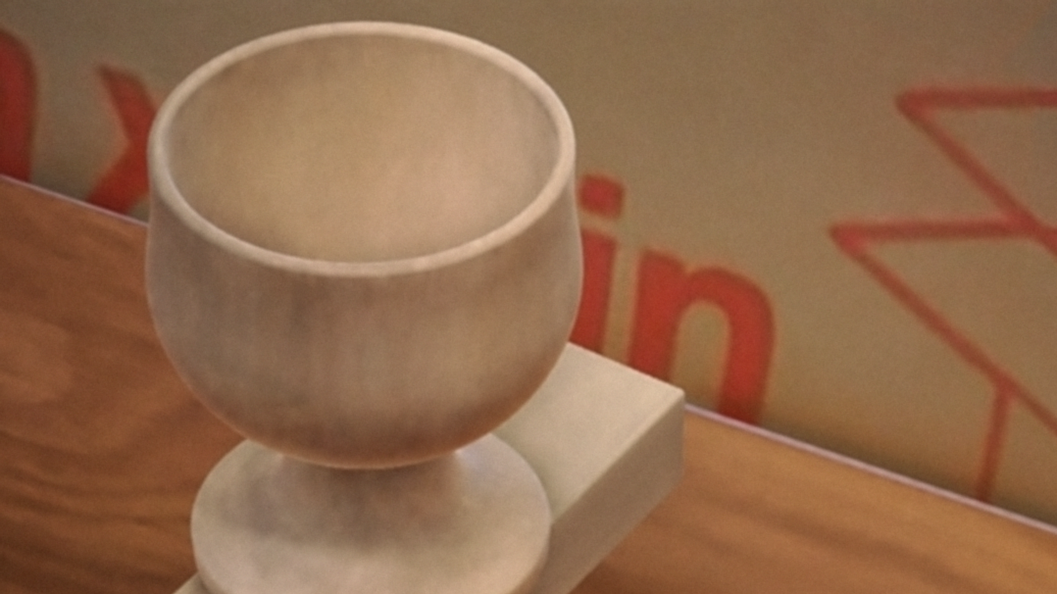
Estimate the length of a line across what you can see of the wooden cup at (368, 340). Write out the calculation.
True size ~ 4.4 cm
Opposite edges: (160, 340), (568, 340)
Apparent size = 568 - 160 = 408 px
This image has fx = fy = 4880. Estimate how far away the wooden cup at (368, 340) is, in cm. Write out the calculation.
Depth = focal length * true size / apparent size = 4880 * 4.4 / 408 = 52.6 cm
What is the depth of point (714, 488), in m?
0.668
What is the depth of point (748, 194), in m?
0.685
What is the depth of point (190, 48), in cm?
71.8
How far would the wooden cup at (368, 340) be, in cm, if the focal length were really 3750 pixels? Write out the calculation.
Depth = focal length * true size / apparent size = 3750 * 4.4 / 408 = 40.4 cm
